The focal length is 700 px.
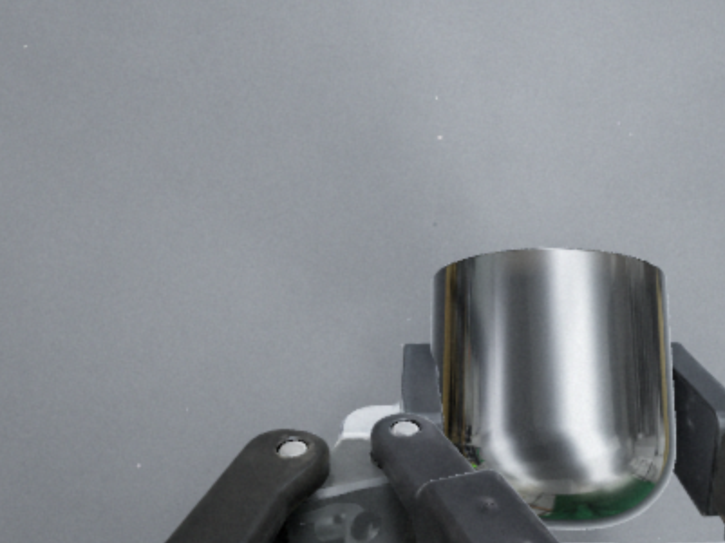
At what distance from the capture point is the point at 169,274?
0.227 m

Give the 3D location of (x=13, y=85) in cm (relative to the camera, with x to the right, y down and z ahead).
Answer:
(-11.5, -6.1, 23.6)

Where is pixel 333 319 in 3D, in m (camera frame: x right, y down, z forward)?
(-0.009, 0.015, 0.223)

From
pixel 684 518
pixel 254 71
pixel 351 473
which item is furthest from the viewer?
pixel 254 71

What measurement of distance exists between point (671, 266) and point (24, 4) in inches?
9.14

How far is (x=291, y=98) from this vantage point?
23.2cm

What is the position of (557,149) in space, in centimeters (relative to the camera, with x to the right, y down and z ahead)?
(6.5, -4.1, 22.7)

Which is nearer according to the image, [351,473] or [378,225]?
[351,473]

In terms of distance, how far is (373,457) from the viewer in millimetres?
120

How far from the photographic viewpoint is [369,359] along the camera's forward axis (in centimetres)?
22.1

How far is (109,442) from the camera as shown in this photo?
221mm

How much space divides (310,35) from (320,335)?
0.331 feet

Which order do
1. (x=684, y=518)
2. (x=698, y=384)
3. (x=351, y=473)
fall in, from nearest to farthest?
1. (x=351, y=473)
2. (x=698, y=384)
3. (x=684, y=518)

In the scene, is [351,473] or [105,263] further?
[105,263]

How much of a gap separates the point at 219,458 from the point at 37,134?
0.395 ft

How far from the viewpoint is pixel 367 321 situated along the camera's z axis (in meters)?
0.223

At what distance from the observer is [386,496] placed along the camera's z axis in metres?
0.116

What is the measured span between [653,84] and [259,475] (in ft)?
0.625

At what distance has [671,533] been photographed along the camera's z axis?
0.211 meters

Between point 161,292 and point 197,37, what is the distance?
0.086 metres

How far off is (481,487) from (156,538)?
154 millimetres

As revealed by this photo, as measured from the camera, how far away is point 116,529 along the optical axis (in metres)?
0.218

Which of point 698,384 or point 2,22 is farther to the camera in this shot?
point 2,22
